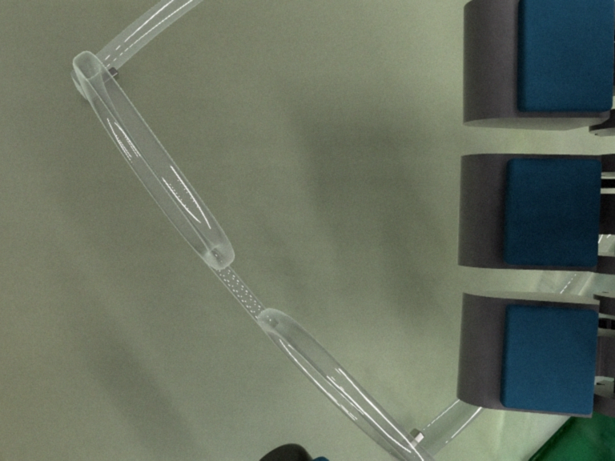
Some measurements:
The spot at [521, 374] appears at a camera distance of 0.122 m.
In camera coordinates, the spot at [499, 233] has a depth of 0.121 m.
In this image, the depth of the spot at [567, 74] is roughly 0.111 m.
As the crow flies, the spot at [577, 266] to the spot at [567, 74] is 0.038 m.
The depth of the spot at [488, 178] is 0.121 m.
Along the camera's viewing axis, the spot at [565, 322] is 0.121 m out.
